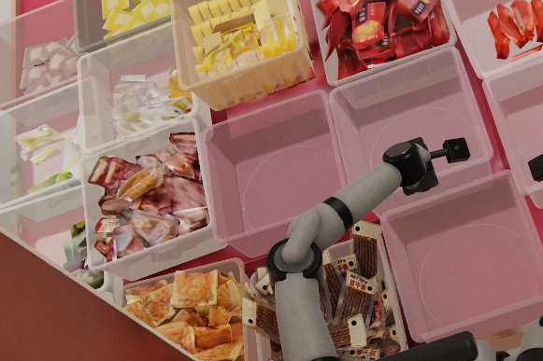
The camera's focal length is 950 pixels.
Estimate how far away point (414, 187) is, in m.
1.654
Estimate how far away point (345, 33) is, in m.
2.165
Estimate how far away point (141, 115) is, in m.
2.281
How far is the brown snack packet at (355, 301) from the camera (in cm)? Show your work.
Actual size ≈ 7.2 cm
Opposite edges: (339, 297), (373, 306)
Size in the image = √((373 − 339)² + (306 − 297)²) = 35 px
Distance from the camera = focal length × actual size / size in the image = 950 × 7.2 / 35 = 195.4 cm
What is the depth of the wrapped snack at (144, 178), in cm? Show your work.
Actual size ≈ 11.8 cm
Opposite edges: (119, 198), (161, 167)
Size in the image = √((161 − 119)² + (198 − 167)²) = 52 px
Distance from the camera = focal length × actual size / size in the image = 950 × 11.8 / 52 = 215.6 cm
